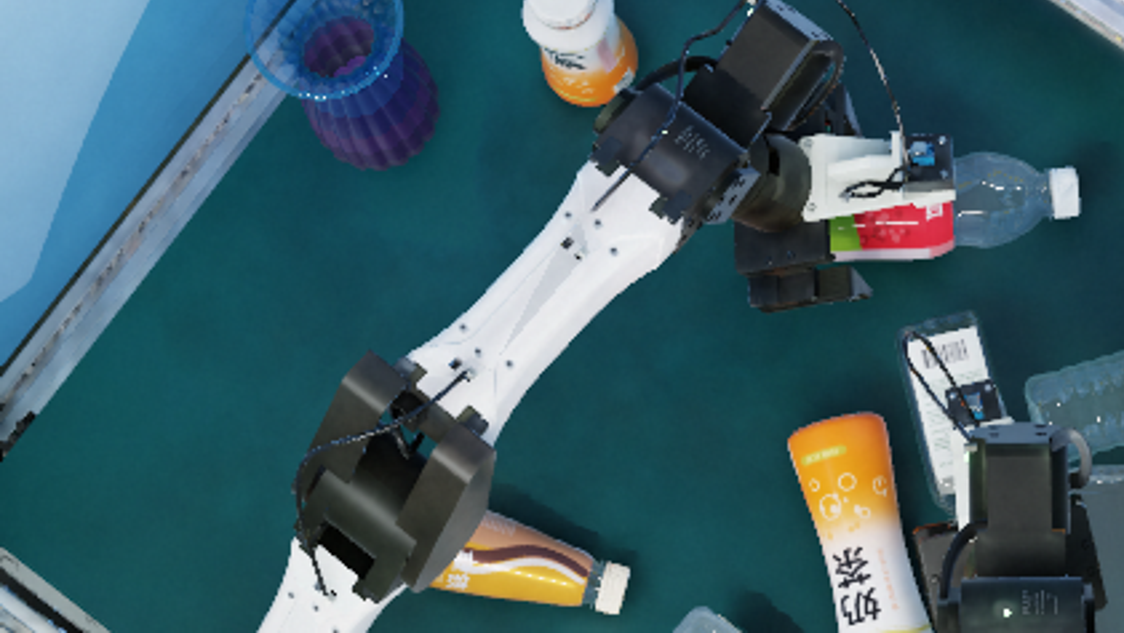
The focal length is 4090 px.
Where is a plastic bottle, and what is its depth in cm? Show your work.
Position in the image: (847, 506)
Endpoints: (820, 538), (899, 520)
Apparent span = sqrt((899 - 820)^2 + (538 - 520)^2) = 81 px
Actual span ≈ 5.0 cm
Distance from the camera = focal length * actual span / apparent span = 4090 * 5.0 / 81 = 252.5 cm
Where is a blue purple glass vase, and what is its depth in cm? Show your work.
Position in the image: (295, 36)
Endpoints: (299, 98), (402, 9)
Apparent span = sqrt((402 - 299)^2 + (98 - 9)^2) = 136 px
Actual span ≈ 8.0 cm
Distance from the camera = focal length * actual span / apparent span = 4090 * 8.0 / 136 = 240.6 cm
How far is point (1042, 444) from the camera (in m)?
2.268
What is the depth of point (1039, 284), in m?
2.578
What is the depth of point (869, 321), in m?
2.581
